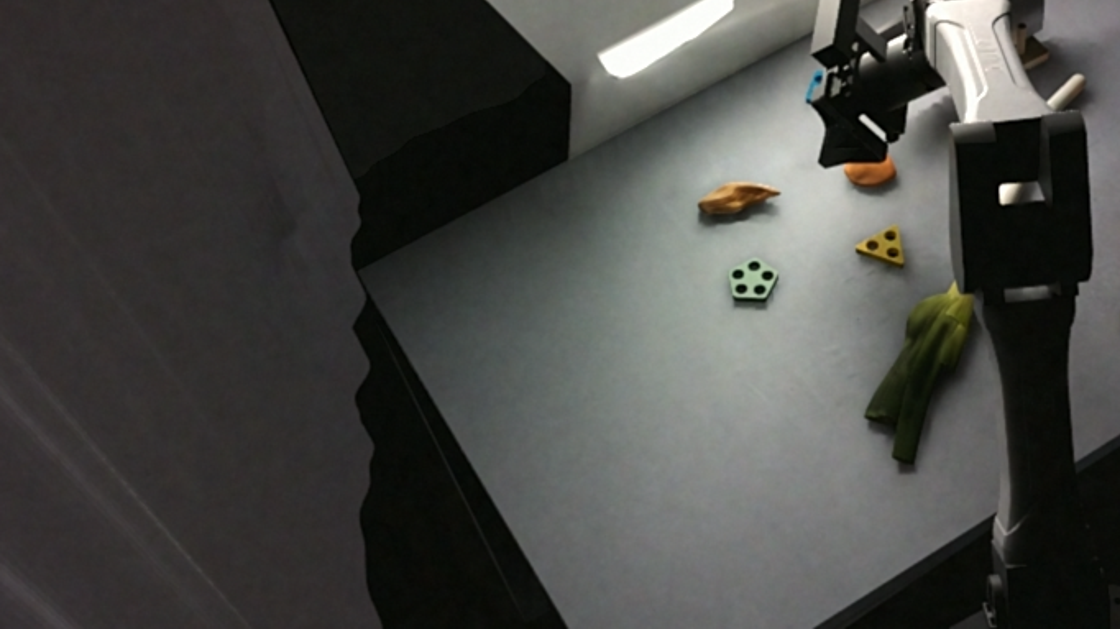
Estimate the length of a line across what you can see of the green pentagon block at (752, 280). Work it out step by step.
True span ≈ 4.8 cm
Opposite edges: (729, 280), (778, 280)
Span in pixels = 778 - 729 = 49 px
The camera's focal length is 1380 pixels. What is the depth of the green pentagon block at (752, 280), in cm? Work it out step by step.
Depth = focal length × true span / span in pixels = 1380 × 4.8 / 49 = 135.2 cm
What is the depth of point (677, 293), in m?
1.39
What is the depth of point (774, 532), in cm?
121.2
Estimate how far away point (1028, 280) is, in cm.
97.8
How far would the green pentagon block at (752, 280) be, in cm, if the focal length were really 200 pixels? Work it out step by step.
Depth = focal length × true span / span in pixels = 200 × 4.8 / 49 = 19.6 cm
